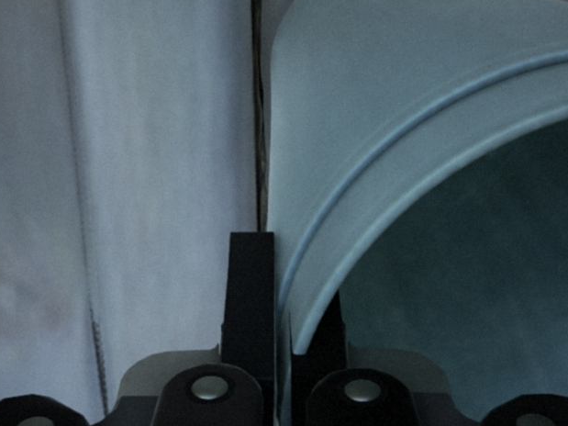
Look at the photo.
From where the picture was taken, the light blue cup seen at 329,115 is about 0.16 metres away.
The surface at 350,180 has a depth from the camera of 0.13 metres.
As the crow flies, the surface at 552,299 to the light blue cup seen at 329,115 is 0.08 metres.
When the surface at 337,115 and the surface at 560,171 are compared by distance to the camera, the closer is the surface at 337,115.
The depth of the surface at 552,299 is 0.21 metres.
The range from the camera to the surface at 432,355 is 0.21 metres.
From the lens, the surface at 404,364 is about 0.13 metres away.
